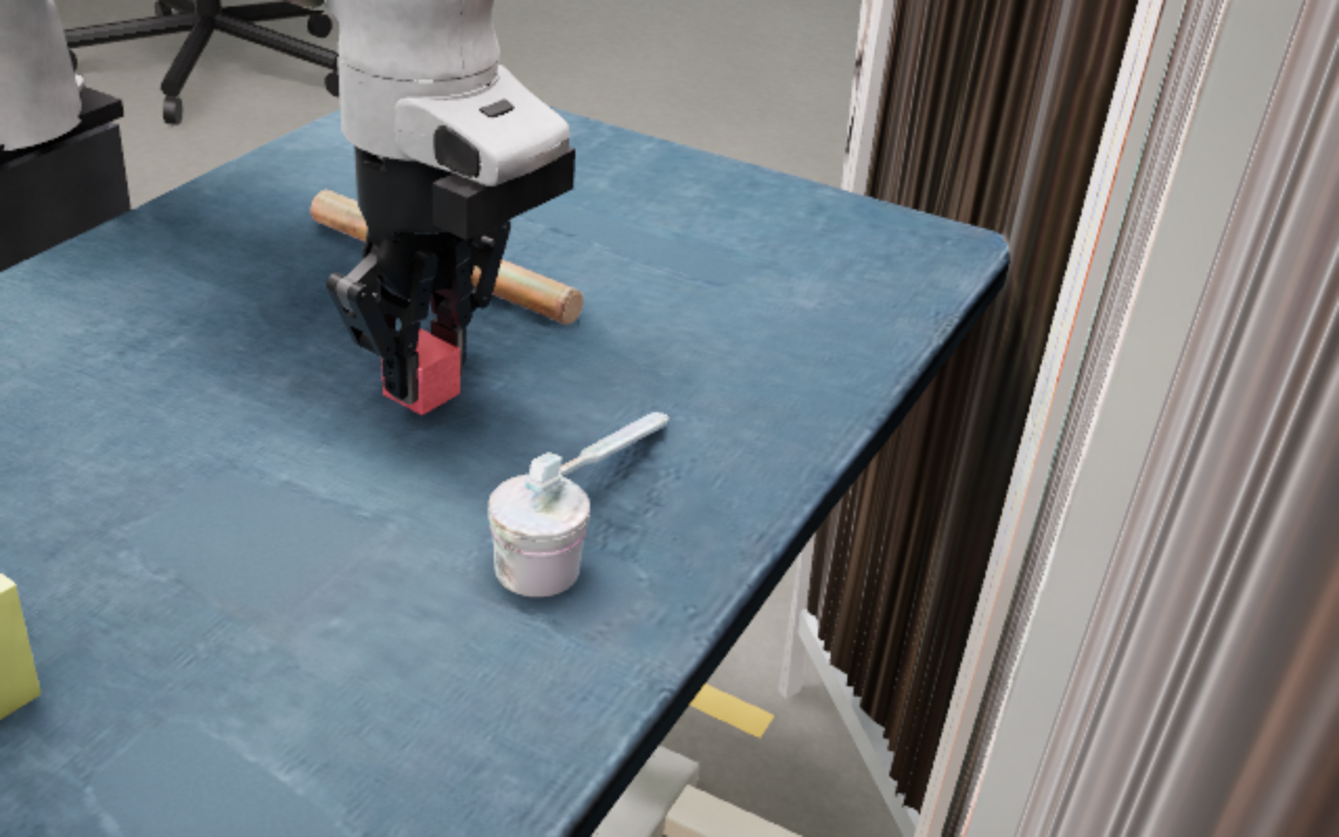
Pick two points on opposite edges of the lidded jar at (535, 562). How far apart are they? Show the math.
Physical size ≈ 4.6 cm
Edges: (494, 562), (579, 564)
Apparent size = √((579 - 494)² + (564 - 562)²) = 85 px
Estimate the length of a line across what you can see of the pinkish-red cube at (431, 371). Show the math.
Physical size ≈ 4.8 cm
Edges: (410, 409), (447, 343)
Apparent size = √((447 - 410)² + (409 - 343)²) = 76 px
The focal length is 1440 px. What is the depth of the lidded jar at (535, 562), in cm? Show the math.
Distance = focal length · physical size / apparent size = 1440 · 4.6 / 85 = 77.9 cm
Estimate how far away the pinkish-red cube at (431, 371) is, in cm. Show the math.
Distance = focal length · physical size / apparent size = 1440 · 4.8 / 76 = 90.9 cm
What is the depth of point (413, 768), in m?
0.671
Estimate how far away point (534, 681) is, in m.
0.724
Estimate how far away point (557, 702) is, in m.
0.713
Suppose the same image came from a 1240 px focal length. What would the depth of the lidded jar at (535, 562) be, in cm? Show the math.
Distance = focal length · physical size / apparent size = 1240 · 4.6 / 85 = 67.1 cm
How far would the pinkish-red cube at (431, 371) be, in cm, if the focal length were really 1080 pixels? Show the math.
Distance = focal length · physical size / apparent size = 1080 · 4.8 / 76 = 68.2 cm
